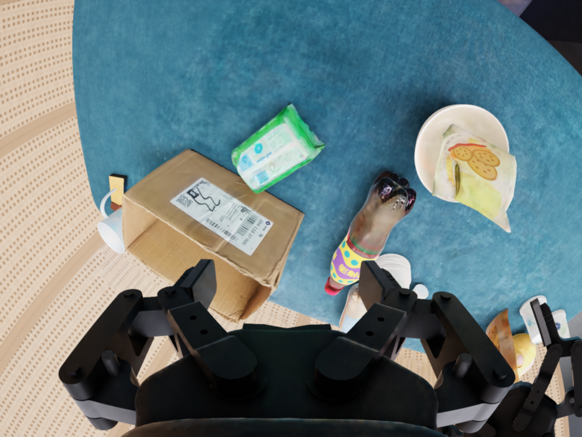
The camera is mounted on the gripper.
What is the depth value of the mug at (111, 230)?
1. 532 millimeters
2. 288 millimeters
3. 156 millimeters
1. 532 millimeters
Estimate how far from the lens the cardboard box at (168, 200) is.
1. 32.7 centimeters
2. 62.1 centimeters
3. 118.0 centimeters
1. 32.7 centimeters
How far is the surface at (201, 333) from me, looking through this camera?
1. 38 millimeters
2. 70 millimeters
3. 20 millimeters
2. 70 millimeters
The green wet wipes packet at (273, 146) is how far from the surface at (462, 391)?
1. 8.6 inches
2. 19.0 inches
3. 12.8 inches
3. 12.8 inches
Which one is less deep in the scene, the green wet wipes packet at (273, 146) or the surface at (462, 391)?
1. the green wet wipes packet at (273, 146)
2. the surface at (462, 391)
2. the surface at (462, 391)
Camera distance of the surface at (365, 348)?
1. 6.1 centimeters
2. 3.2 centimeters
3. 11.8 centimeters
1. 6.1 centimeters
